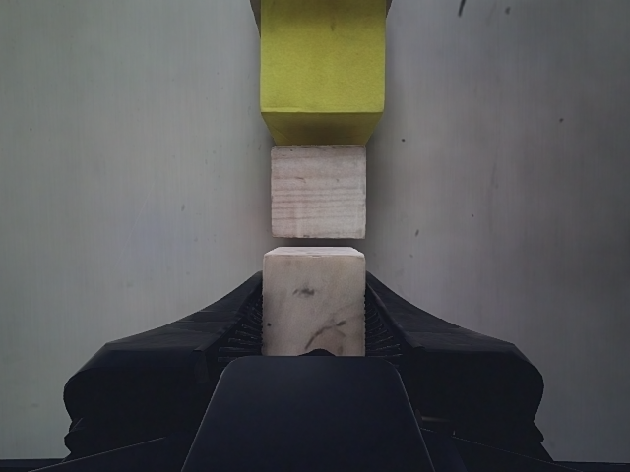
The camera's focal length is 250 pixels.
Give the depth of the striped grain wooden cube at (325, 207) relative to the camera.
(A) 86 millimetres (B) 134 millimetres
(B)
I want to know how far the spot at (277, 60) is from the camera.
(A) 60 millimetres (B) 122 millimetres
(B)
Is the spot at (538, 22) more than 80 millimetres from where the picture was taken?
(A) No (B) Yes
(B)
Quick one: depth of the spot at (28, 380)?
(A) 99 millimetres (B) 190 millimetres
(B)
Estimate the true distance between the striped grain wooden cube at (325, 207) and the spot at (542, 227).
(A) 166 millimetres (B) 235 millimetres (C) 118 millimetres
(A)
What is the depth value of the spot at (444, 196)?
(A) 560 millimetres (B) 320 millimetres (C) 183 millimetres
(C)
I want to know how far the spot at (250, 259) is from the camera.
(A) 89 millimetres (B) 186 millimetres
(B)
Measure the spot at (250, 259) to the spot at (28, 380), straight line.
(A) 405 millimetres (B) 191 millimetres (C) 43 millimetres (D) 90 millimetres
(B)
